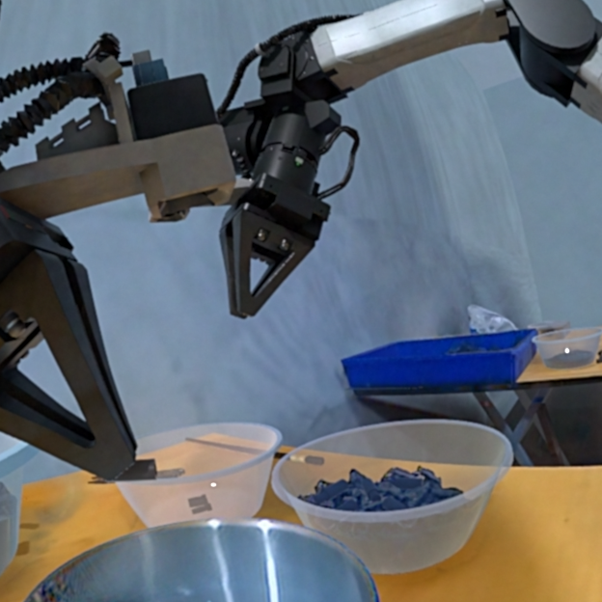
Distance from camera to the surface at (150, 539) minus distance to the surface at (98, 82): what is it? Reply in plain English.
1.4 inches behind.
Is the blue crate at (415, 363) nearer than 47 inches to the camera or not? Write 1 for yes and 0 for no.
1
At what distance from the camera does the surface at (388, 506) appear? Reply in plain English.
Approximately 8.2 inches.
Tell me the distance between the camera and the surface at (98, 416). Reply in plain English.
Roughly 4.6 inches.
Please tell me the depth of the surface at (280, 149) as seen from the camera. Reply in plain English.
Around 13.0 inches.
